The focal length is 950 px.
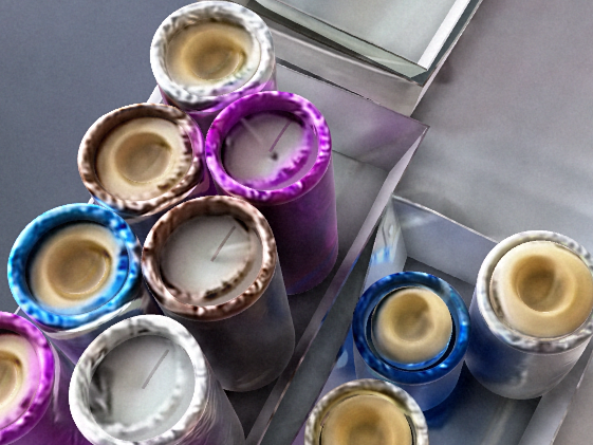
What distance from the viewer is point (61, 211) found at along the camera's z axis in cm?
38.1

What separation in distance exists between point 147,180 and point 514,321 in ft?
0.528

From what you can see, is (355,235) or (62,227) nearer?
(62,227)

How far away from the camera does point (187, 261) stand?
0.376 metres

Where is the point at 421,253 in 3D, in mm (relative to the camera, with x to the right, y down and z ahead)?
(62, 15, 474)

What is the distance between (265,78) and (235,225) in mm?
68

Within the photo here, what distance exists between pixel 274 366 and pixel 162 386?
0.306 ft

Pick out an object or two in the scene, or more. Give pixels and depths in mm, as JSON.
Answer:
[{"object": "small blue candle", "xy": [404, 315], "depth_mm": 412}, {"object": "tall purple candle", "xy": [12, 385], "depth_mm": 364}, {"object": "tall silver candle", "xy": [121, 377], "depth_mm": 358}, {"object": "tall brown candle", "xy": [206, 267], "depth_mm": 375}, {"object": "small silver candle", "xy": [368, 431], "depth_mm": 395}]

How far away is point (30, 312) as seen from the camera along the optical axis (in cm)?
36.4

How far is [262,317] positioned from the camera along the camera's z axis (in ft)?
1.257

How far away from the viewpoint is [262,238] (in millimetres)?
371

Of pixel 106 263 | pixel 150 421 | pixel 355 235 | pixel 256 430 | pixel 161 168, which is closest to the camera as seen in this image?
pixel 150 421

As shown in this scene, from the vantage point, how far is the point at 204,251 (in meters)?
0.378

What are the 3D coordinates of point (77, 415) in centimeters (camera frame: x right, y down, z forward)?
(-7.9, 7.0, 34.5)

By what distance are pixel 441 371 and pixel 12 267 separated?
0.586 ft

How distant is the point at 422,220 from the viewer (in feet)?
1.503

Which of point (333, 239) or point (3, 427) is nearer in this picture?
point (3, 427)

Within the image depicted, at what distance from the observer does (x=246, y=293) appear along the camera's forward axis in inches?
14.19
